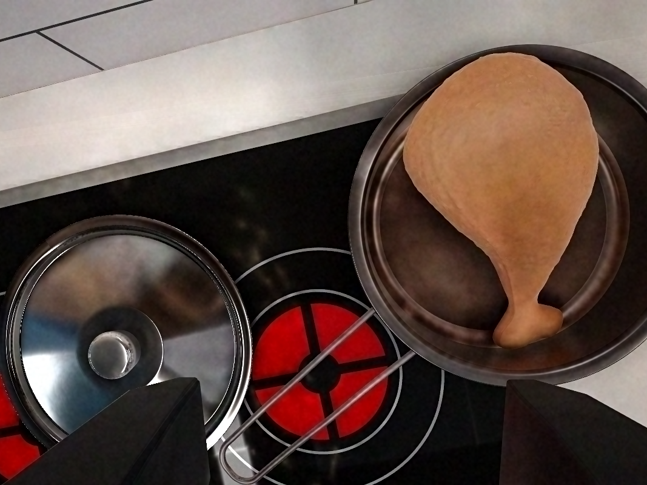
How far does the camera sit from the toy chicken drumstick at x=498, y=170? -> about 108 mm
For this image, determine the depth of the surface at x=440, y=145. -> about 112 mm
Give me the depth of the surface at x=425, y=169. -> about 116 mm
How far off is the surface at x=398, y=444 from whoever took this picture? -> about 165 mm
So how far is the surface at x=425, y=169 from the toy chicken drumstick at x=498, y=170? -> about 18 mm
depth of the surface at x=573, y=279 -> about 156 mm
